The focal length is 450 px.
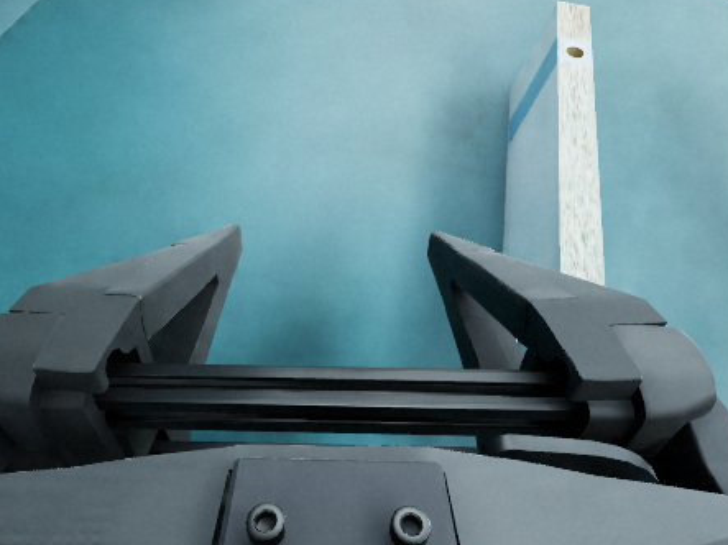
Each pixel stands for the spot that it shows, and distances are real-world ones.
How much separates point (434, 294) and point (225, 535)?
6.86 inches

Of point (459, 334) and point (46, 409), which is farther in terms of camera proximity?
point (459, 334)

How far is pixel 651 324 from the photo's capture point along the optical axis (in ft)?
0.31

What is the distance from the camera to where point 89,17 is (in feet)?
0.88

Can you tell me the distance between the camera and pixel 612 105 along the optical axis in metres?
0.28

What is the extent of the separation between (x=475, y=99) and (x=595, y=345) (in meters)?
0.22

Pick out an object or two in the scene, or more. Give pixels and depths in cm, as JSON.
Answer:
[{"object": "board", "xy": [554, 196], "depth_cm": 18.3}]

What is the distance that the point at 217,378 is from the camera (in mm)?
89

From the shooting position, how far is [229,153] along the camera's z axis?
237 mm

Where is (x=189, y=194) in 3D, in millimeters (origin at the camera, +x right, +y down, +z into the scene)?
(-89, -39, 223)

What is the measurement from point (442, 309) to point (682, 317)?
115 mm

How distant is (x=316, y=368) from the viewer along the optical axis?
92mm

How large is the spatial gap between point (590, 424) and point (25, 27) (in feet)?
1.14

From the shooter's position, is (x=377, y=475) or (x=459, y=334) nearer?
(x=377, y=475)

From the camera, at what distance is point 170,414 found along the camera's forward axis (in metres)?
0.09

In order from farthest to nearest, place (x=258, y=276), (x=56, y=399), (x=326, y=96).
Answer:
(x=326, y=96) → (x=258, y=276) → (x=56, y=399)

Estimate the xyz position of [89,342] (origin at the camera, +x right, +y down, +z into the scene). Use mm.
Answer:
(-52, 13, 80)

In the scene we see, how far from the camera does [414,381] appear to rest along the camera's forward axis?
9.2cm
